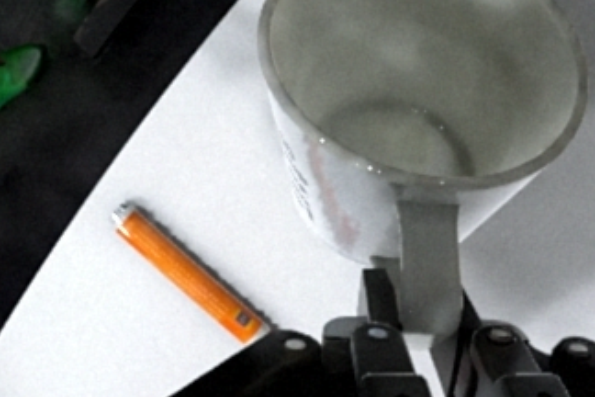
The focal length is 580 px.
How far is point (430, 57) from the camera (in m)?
0.21
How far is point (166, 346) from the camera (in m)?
0.34
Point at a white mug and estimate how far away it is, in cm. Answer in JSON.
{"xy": [430, 129], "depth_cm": 23.4}
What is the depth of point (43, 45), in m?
1.02
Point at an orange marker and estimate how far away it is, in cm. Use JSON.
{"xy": [208, 285], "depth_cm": 30.1}
